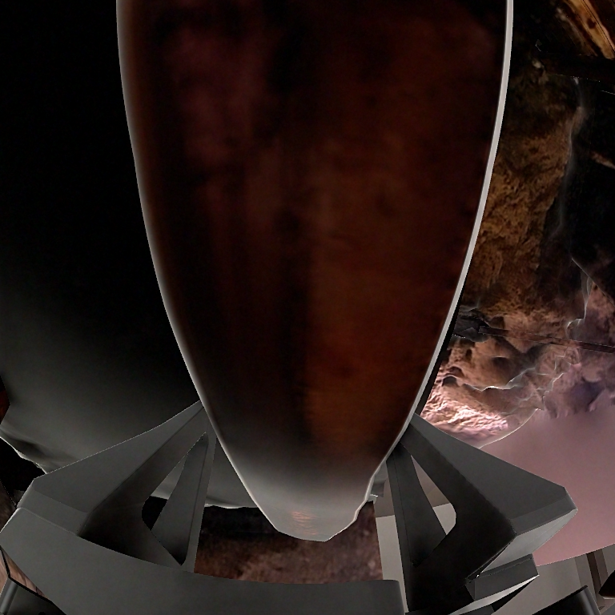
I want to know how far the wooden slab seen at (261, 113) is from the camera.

1.5 inches.

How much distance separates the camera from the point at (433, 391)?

65.5 inches.

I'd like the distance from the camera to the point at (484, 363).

51.8 inches.

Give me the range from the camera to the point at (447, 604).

1.6 inches.

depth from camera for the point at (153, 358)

5.6 inches.

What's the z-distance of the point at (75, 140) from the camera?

2.9 inches.

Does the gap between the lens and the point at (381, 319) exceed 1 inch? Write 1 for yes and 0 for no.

1

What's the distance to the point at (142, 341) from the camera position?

5.3 inches.

